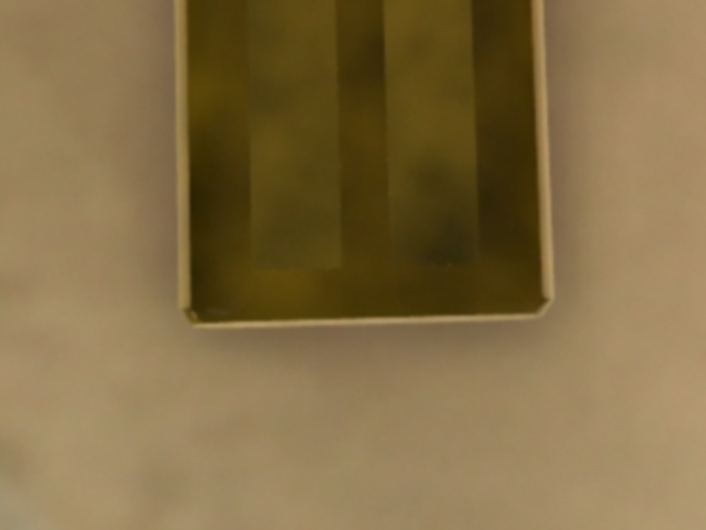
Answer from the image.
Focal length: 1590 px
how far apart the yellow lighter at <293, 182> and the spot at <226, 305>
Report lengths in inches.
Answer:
~0.3 in
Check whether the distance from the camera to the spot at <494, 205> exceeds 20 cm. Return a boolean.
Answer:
false
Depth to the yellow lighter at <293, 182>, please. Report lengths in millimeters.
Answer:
~98 mm
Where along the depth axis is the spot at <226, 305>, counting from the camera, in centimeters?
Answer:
~9.8 cm
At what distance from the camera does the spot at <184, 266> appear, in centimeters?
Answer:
~10.0 cm
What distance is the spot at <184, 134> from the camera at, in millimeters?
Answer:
~100 mm
